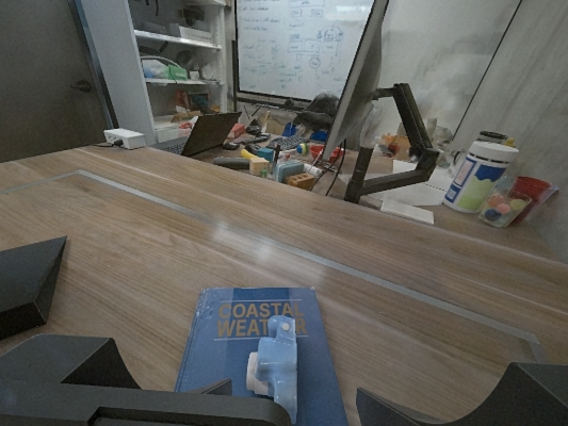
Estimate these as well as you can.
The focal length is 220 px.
Tell me the distance between the white canister at (471, 196) and the white power strip box at (120, 136). I need it in cm.
123

What's the straight distance from the clear cup at (498, 210) over to the red cup at (536, 195)? I need it in cm.
11

nearer the camera? the clear cup at (498, 210) or the black laptop at (203, 132)
clear cup

Which is nearer to the camera, would you say: the red cup at (536, 195) or the white power strip box at (120, 136)?
red cup

Straight-line distance, the spot at (373, 86) to the black laptop at (203, 132)? I need it in cm.
66

